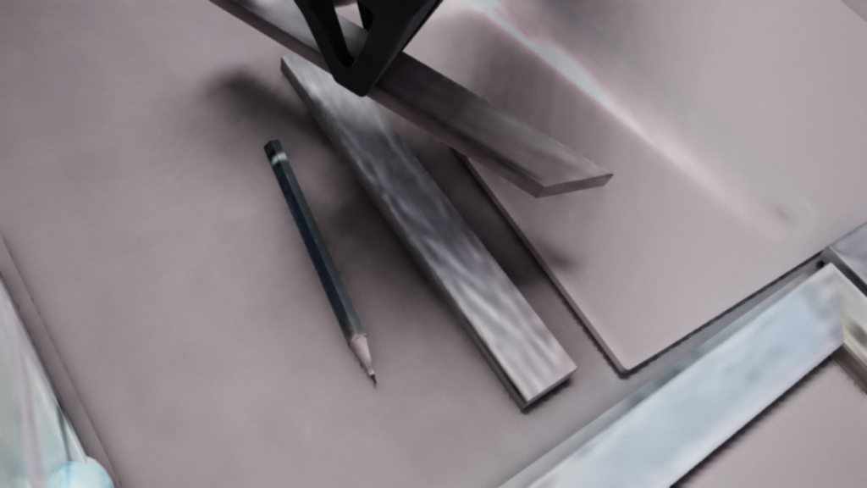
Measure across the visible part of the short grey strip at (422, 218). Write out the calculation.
Physical size ≈ 2.7 cm
Edge pixels: (397, 236), (448, 200)
Size in the image = √((448 - 397)² + (236 - 200)²) = 62 px
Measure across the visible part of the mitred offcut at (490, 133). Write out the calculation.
Physical size ≈ 2.4 cm
Edge pixels: (474, 160), (504, 110)
Size in the image = √((504 - 474)² + (160 - 110)²) = 58 px
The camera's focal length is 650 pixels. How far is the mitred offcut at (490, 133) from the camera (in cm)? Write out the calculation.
Depth = focal length × physical size / size in the image = 650 × 2.4 / 58 = 26.9 cm
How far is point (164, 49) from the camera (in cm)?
31.9
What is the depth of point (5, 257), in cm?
24.6
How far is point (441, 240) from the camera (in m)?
0.273
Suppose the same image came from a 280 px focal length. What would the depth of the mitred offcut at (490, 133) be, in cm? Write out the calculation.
Depth = focal length × physical size / size in the image = 280 × 2.4 / 58 = 11.6 cm
